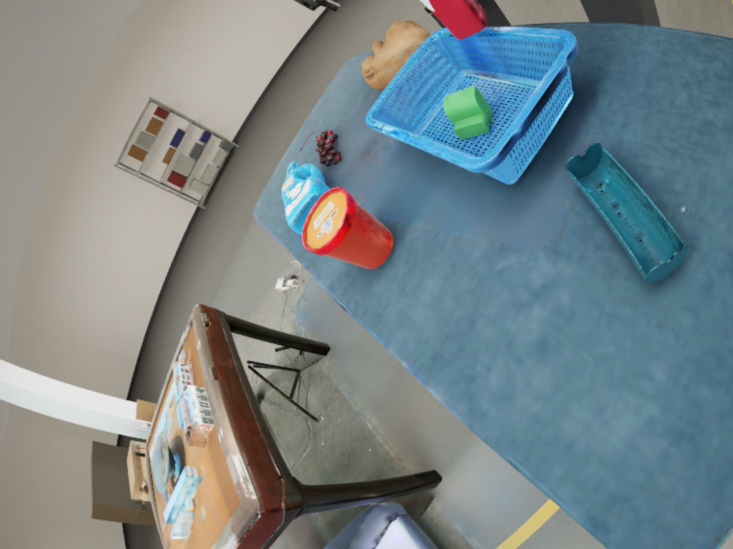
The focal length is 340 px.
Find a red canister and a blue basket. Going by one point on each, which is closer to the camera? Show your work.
Red canister: at (368, 235), depth ≈ 54.0 cm
Blue basket: at (378, 117), depth ≈ 60.7 cm
Depths: 54.0 < 60.7
Closer: red canister
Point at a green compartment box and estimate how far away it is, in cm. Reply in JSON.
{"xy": [470, 119], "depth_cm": 50.8}
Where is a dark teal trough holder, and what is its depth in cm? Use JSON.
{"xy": [657, 236], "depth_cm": 27.7}
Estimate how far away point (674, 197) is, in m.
0.27
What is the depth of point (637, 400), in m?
0.25
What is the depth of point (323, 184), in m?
0.75
